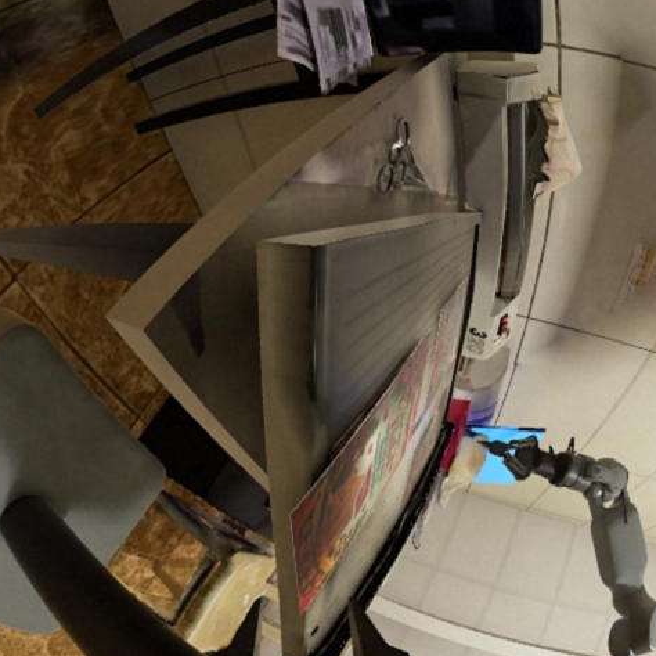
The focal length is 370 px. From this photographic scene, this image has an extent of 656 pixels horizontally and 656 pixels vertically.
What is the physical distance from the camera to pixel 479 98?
1.190 ft

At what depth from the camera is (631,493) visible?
106.1 cm

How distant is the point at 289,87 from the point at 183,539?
61.69 inches

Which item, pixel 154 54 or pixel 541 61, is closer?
pixel 541 61

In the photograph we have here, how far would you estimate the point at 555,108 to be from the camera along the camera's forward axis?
39.3 cm

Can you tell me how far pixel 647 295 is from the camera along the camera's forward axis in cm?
59.7

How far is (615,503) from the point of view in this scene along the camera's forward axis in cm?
56.2

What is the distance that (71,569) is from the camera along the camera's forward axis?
1.223 feet

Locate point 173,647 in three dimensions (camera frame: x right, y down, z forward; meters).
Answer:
(-0.182, 0.398, 0.317)

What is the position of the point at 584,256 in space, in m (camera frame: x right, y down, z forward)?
(0.527, -0.147, 0.636)

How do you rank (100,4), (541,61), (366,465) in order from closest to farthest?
(366,465) < (541,61) < (100,4)

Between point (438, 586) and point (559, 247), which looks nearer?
point (559, 247)

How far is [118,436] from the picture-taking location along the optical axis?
674mm

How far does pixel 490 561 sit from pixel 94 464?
5.783 ft

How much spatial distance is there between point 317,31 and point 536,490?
1.77 metres

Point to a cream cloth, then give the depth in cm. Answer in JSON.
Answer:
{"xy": [557, 140], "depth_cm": 39.5}

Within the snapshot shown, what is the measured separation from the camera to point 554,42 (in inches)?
15.42

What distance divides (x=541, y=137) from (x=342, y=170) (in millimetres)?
381
